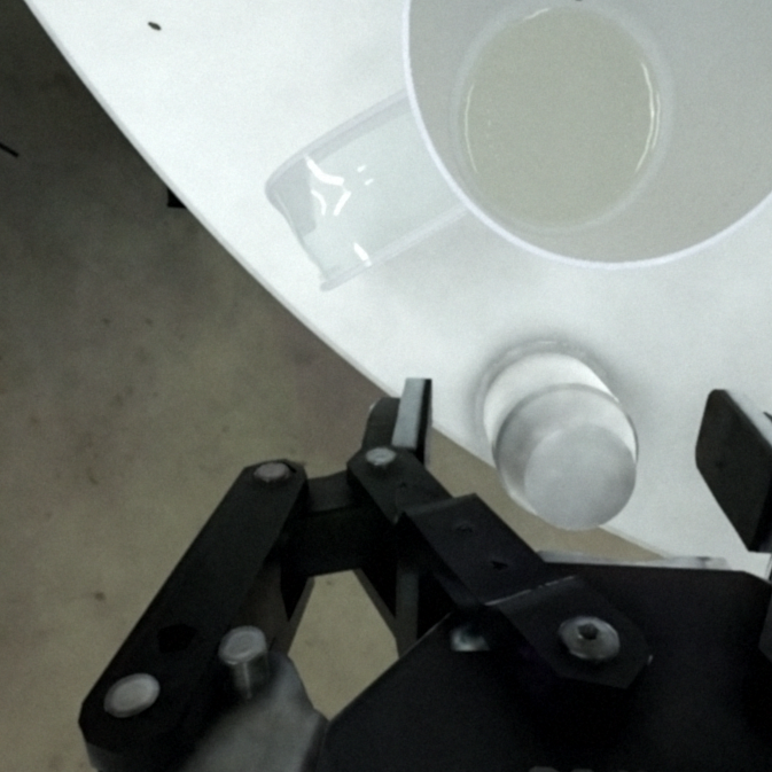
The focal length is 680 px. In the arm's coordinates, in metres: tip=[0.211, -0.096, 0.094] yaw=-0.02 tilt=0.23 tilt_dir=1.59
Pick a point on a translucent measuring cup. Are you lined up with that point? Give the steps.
Translucent measuring cup: at (647, 129)
Where the gripper would land: (537, 369)
Gap right in the picture ≈ 0.027 m
Gap up in the picture ≈ 0.075 m
Picture right, in the arm's axes = (cos(yaw), sin(yaw)) = (cos(-0.02), sin(-0.02)) = (1.000, -0.020)
Picture up, in the arm's axes = (-sin(yaw), cos(yaw)) = (0.020, 1.000)
Move = gap right × picture right + gap up × picture up = 0.027 × (1.000, -0.020) + 0.075 × (0.020, 1.000) = (0.029, 0.074) m
Goal = tip + move = (0.211, -0.096) + (0.029, 0.074) = (0.240, -0.022) m
Length of the move = √(0.029² + 0.074²) = 0.079 m
Lined up (within 0.02 m)? 0.079 ≥ 0.02, so no
